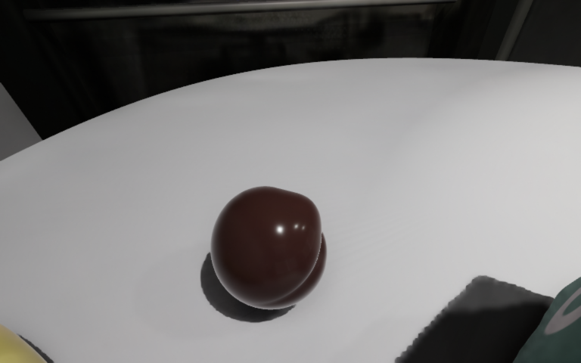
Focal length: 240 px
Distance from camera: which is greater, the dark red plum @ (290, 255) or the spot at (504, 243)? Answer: the spot at (504, 243)
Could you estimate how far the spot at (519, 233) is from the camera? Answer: 14.5 cm
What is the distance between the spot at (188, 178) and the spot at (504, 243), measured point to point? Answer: 21.9 cm
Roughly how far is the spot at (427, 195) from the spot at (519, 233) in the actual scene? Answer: 5.3 cm
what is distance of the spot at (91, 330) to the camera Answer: 10.7 cm
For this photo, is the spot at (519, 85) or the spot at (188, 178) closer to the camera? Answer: the spot at (188, 178)
